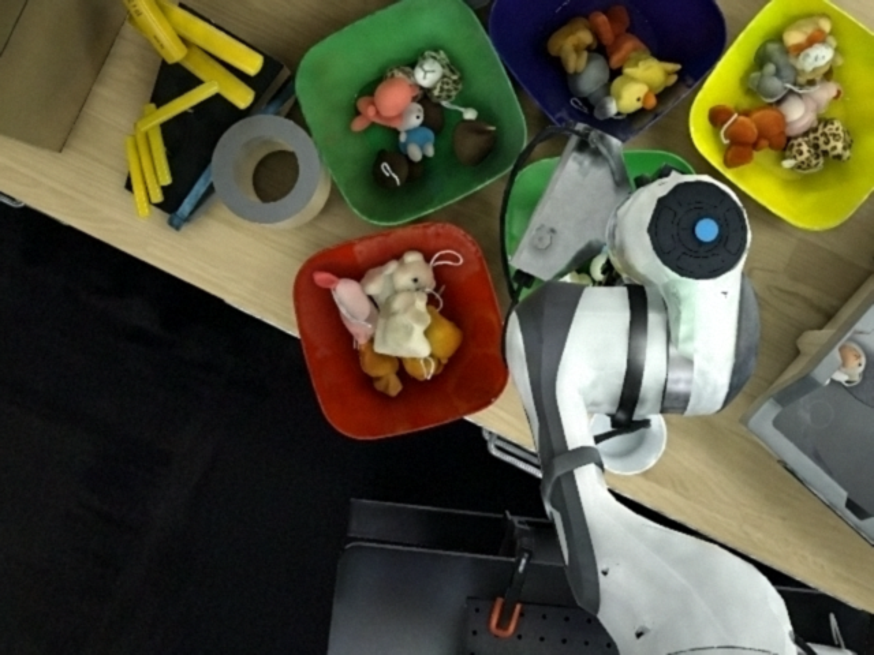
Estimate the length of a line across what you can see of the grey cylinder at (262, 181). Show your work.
True size ≈ 10.0 cm
Endpoints: (232, 212), (308, 135)
Size in the image = √((308 - 232)² + (212 - 135)²) = 108 px
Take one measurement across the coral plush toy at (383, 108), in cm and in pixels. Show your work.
True size ≈ 4.3 cm
Endpoints: (381, 83), (386, 125)
Size in the image = √((386 - 381)² + (125 - 83)²) = 42 px
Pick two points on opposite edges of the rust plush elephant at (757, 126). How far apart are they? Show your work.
True size ≈ 6.6 cm
Endpoints: (721, 138), (785, 117)
Size in the image = √((785 - 721)² + (138 - 117)²) = 67 px
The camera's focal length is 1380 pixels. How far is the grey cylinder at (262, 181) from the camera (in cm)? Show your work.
Distance from the camera = focal length · true size / size in the image = 1380 · 10.0 / 108 = 127.8 cm
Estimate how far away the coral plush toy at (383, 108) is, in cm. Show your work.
Distance from the camera = focal length · true size / size in the image = 1380 · 4.3 / 42 = 141.3 cm
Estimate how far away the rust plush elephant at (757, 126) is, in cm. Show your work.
Distance from the camera = focal length · true size / size in the image = 1380 · 6.6 / 67 = 135.9 cm
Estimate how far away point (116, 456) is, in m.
2.32
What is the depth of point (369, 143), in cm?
142.5
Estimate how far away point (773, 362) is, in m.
1.45
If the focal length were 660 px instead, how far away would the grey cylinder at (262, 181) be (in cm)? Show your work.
Distance from the camera = focal length · true size / size in the image = 660 · 10.0 / 108 = 61.1 cm
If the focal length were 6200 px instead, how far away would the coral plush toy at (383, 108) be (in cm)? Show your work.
Distance from the camera = focal length · true size / size in the image = 6200 · 4.3 / 42 = 634.8 cm
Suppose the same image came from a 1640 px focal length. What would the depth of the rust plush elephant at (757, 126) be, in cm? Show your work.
Distance from the camera = focal length · true size / size in the image = 1640 · 6.6 / 67 = 161.6 cm
